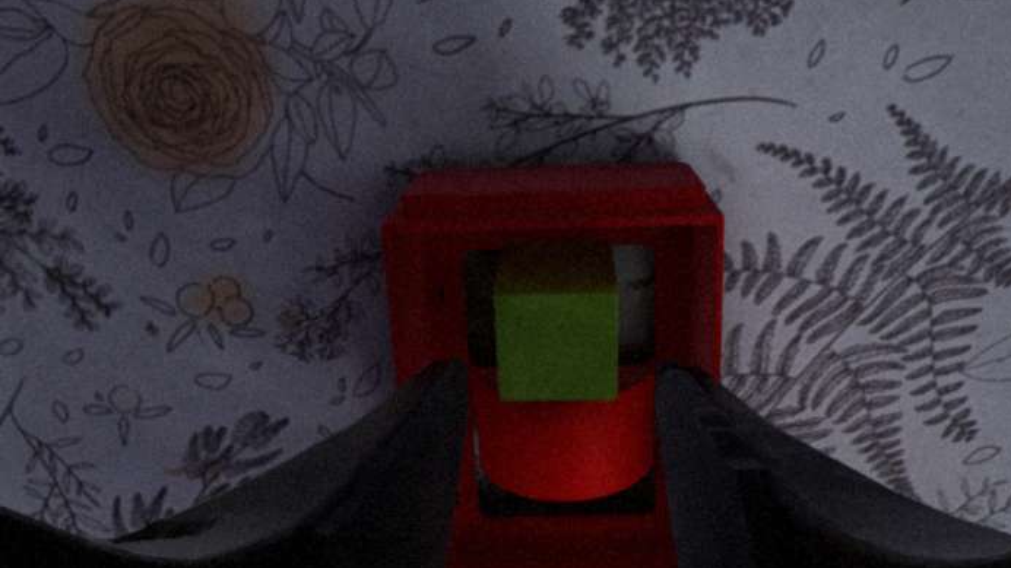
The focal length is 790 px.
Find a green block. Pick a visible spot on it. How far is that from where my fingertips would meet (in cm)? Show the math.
Where the fingertips would meet: pixel (560, 356), depth ≈ 14.1 cm
Green block: pixel (560, 349), depth ≈ 16.0 cm
Ahead = object depth - fingertip depth = 16.0 - 14.1 = 1.9 cm
Right of the fingertips ≈ 0.0 cm
Down from the fingertips ≈ 0.2 cm
Distance = √(ahead² + right² + down²) = √(1.9² + 0.0² + 0.2²) = 1.9 cm
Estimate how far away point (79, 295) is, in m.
0.19
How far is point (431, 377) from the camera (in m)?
0.13
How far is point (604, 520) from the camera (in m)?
0.20
